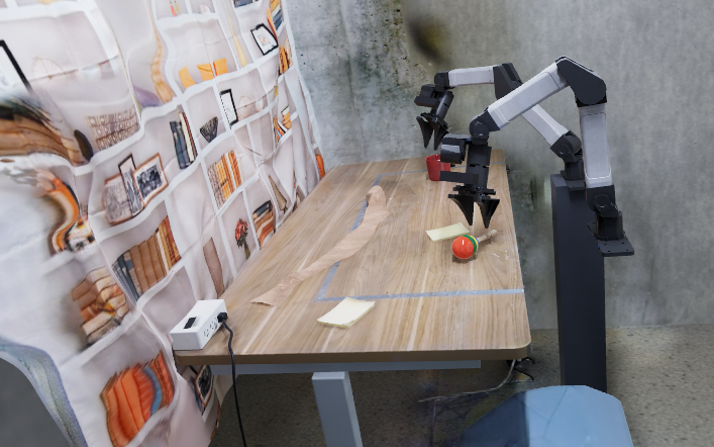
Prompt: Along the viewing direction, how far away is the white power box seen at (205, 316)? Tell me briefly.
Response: The camera is 1.24 m from the white power box seen at (205, 316).

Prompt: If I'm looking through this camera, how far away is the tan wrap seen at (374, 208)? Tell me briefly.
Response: Around 1.86 m.

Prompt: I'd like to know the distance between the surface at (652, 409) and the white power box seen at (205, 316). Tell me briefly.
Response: They're about 1.66 m apart.

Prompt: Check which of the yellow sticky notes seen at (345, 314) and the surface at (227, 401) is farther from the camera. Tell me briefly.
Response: The surface at (227, 401) lies farther out.

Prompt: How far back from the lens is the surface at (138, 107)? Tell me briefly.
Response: Roughly 1.17 m from the viewpoint.

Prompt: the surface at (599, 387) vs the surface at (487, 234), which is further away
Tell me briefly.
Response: It would be the surface at (599, 387).

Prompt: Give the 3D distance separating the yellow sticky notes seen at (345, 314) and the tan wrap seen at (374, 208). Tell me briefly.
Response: Roughly 0.68 m in a straight line.

